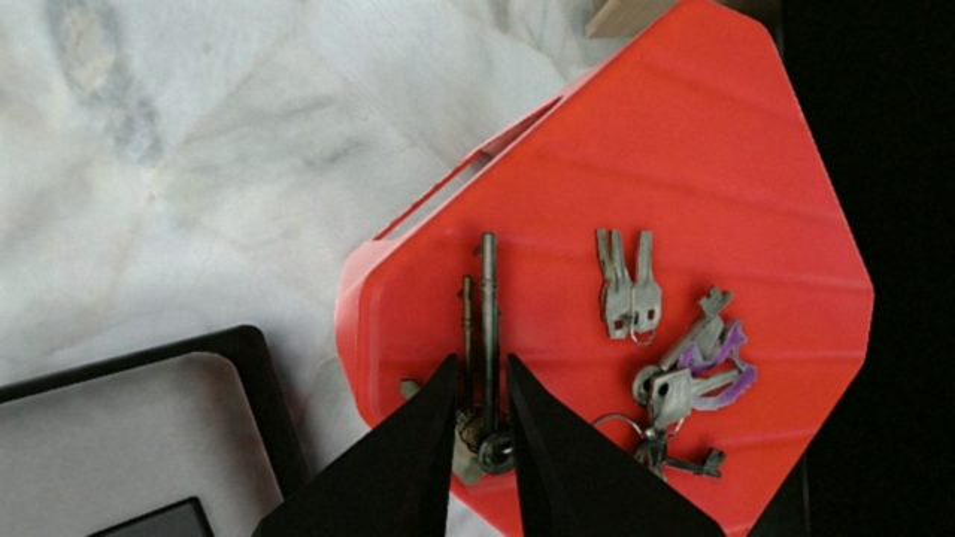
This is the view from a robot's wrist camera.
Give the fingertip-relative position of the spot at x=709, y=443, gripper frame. Right: 13.1 cm, down: 7.6 cm, forward: 2.2 cm.
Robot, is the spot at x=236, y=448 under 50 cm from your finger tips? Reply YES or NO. YES.
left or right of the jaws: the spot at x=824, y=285 Right.
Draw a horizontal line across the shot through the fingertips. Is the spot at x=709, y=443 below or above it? Below.
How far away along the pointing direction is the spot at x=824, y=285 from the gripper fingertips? 7.6 cm.
